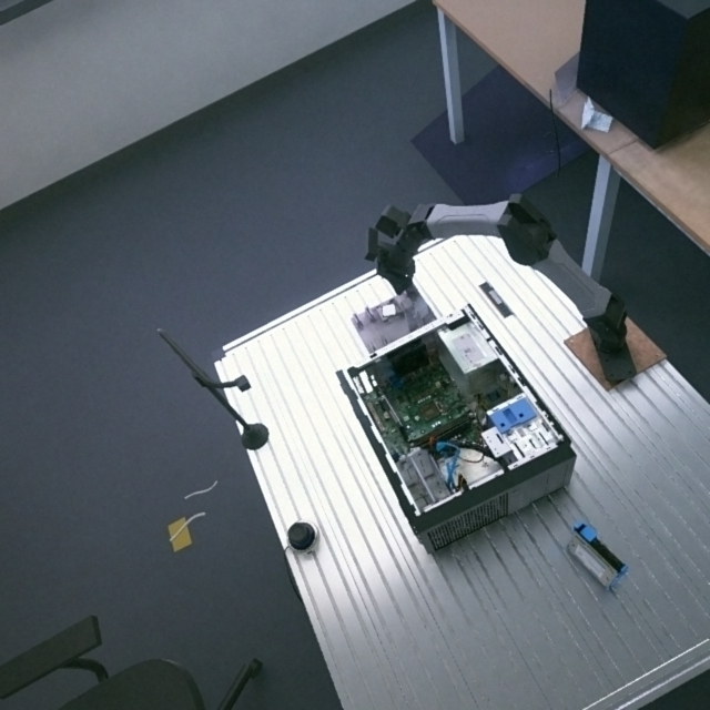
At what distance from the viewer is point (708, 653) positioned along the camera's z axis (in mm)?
1088

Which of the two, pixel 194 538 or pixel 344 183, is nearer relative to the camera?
pixel 194 538

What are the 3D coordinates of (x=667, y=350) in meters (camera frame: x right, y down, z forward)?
(1.171, -0.019, 2.196)

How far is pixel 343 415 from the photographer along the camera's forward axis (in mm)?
1508

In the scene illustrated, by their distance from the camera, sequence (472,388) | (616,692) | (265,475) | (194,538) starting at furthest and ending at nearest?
(194,538) > (265,475) > (472,388) > (616,692)

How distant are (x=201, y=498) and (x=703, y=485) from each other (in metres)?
1.740

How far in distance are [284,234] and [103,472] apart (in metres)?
1.398

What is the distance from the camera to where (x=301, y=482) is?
1.438 m

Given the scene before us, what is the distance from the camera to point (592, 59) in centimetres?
182.1

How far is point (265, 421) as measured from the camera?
5.069ft

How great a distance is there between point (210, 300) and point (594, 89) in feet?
6.079

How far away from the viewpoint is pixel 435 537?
4.016 ft

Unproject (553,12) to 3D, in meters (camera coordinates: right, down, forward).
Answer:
(0.749, -1.295, 2.217)

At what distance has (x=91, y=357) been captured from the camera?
9.254 ft

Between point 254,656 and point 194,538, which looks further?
point 194,538

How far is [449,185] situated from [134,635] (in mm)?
2353

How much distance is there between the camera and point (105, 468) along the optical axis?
8.120 ft
